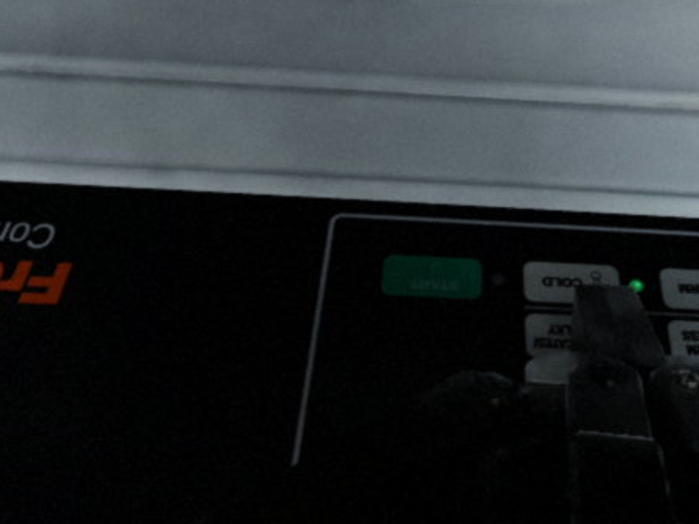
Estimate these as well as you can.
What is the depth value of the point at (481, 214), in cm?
Roughly 20.8 cm from the viewpoint.
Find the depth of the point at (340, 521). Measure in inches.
Close to 3.8 in.
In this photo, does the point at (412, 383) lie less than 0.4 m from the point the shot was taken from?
yes
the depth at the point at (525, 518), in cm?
Maybe 12.1 cm.
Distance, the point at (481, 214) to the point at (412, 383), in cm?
Just about 5.2 cm.
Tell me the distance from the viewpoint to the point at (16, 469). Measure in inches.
6.9 in, roughly.
